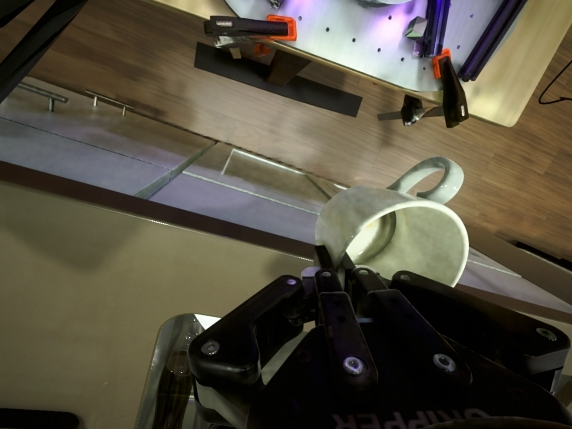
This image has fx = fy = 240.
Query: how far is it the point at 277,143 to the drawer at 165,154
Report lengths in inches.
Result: Approximately 26.9 inches
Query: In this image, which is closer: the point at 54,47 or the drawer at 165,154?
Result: The drawer at 165,154
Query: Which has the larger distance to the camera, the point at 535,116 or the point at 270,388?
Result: The point at 535,116
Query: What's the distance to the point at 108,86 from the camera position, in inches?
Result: Approximately 36.6 inches
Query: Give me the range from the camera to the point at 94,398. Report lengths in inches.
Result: Approximately 10.9 inches
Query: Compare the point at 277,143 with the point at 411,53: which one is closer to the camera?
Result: The point at 411,53
